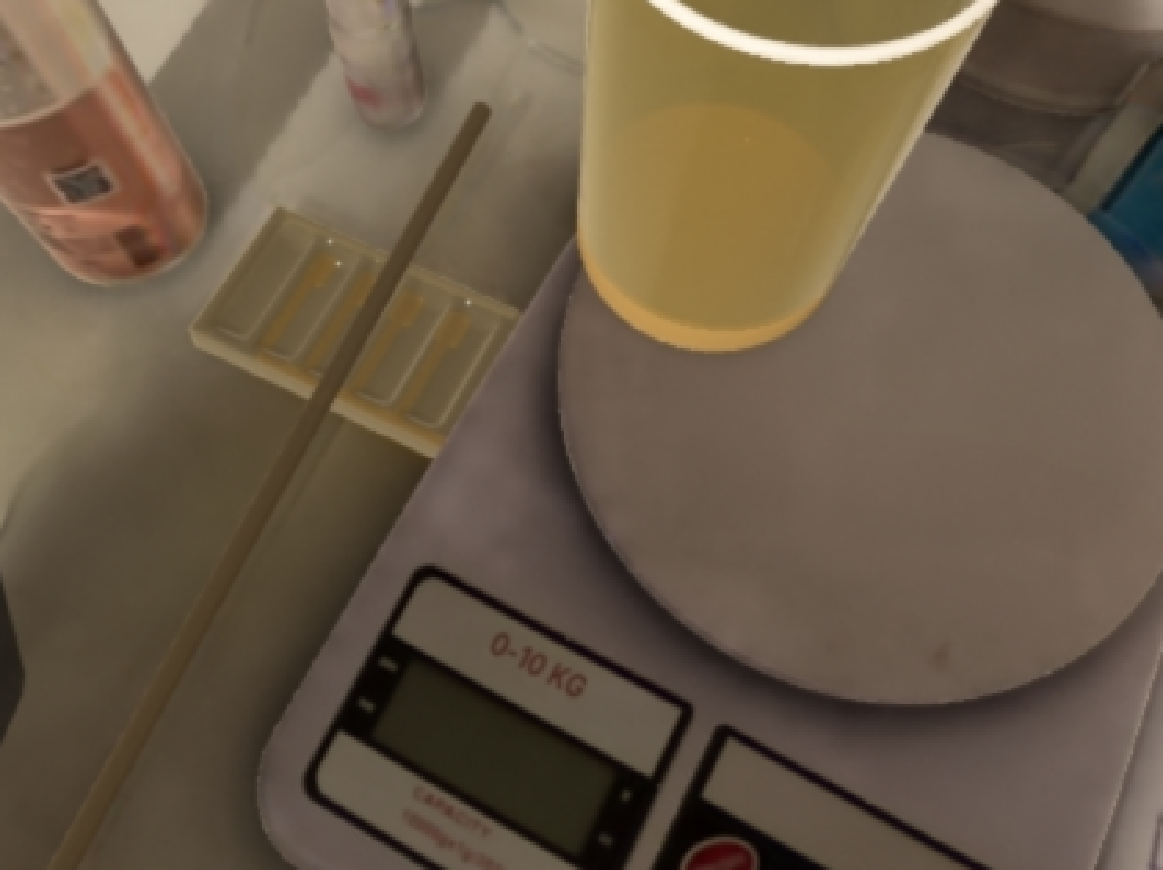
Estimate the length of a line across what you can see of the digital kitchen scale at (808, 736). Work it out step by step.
Real span ~ 16.6 cm
Opposite edges: (461, 412), (1118, 796)
Span in pixels = sqrt((1118 - 461)**2 + (796 - 412)**2) = 761 px
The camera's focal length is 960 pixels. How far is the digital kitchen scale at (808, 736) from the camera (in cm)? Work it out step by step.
Distance = focal length * real span / span in pixels = 960 * 16.6 / 761 = 20.9 cm
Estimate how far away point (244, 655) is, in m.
0.241
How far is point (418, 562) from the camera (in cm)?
22.5
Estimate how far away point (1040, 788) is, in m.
0.204
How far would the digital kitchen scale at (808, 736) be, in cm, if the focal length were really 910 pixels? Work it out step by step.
Distance = focal length * real span / span in pixels = 910 * 16.6 / 761 = 19.9 cm
